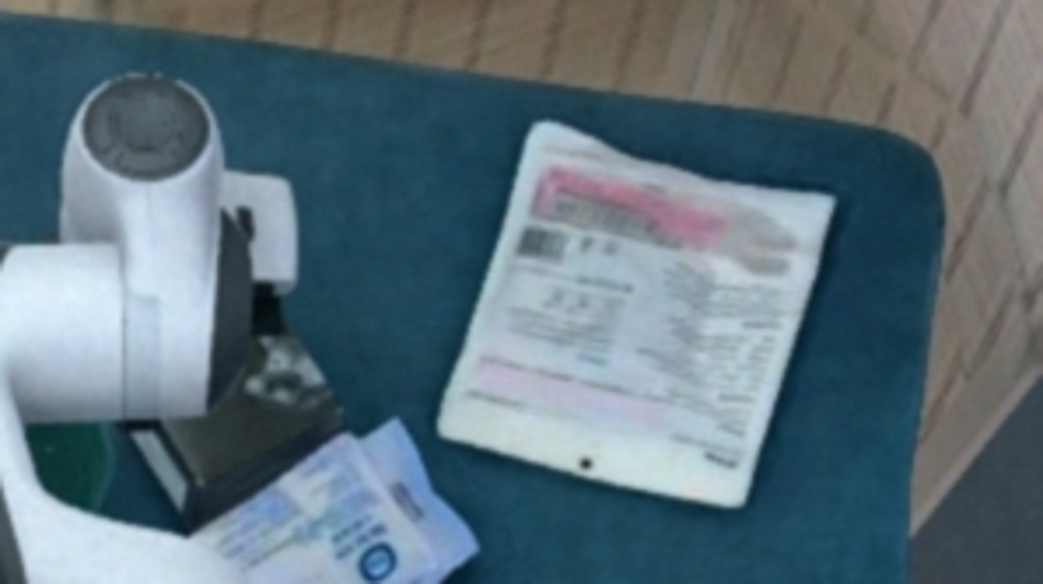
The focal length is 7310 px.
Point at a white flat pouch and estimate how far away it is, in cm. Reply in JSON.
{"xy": [701, 302], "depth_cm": 461.2}
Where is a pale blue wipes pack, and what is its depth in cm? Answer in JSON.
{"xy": [379, 515], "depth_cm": 449.5}
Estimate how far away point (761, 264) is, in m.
4.630
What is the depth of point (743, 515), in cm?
458.3
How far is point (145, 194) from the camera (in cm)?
390.3
